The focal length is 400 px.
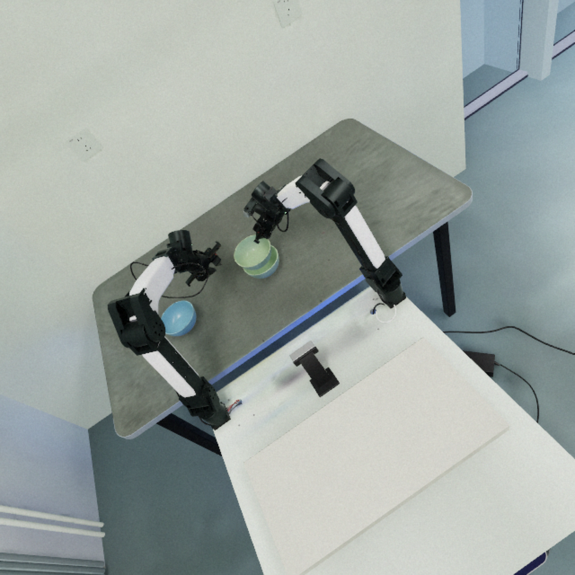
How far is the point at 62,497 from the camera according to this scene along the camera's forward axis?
1821 mm

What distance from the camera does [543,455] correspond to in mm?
803

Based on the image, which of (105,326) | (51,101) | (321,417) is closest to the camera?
(321,417)

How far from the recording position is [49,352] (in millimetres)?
1847

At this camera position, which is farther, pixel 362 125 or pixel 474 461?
pixel 362 125

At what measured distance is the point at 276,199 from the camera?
3.700 feet

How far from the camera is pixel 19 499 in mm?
1619

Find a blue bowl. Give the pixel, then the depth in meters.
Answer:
[175, 318], 1.427 meters

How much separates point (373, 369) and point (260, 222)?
571 mm

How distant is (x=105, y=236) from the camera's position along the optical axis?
162.2cm

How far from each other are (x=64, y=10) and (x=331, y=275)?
110.0 centimetres

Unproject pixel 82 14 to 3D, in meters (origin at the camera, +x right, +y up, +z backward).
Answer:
(-0.602, 0.799, -1.171)

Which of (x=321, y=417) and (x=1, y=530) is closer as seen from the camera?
(x=321, y=417)

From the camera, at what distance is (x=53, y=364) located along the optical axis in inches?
74.66

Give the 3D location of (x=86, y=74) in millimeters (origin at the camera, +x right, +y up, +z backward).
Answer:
(-635, 674, -1263)

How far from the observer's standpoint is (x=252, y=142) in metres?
1.65

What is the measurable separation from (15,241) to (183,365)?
958 mm

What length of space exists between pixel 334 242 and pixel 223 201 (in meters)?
0.62
